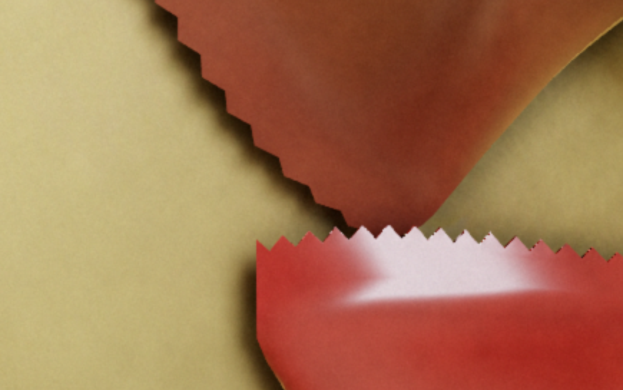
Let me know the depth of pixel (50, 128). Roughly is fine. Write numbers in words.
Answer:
twelve centimetres
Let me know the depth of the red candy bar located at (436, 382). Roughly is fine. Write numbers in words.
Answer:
ten centimetres
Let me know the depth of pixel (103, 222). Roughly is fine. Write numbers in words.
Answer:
twelve centimetres
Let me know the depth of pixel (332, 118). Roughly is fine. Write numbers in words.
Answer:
eleven centimetres
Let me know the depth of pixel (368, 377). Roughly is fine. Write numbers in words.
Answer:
eleven centimetres
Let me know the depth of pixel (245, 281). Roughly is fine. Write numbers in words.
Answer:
twelve centimetres
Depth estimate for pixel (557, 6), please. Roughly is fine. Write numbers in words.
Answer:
ten centimetres
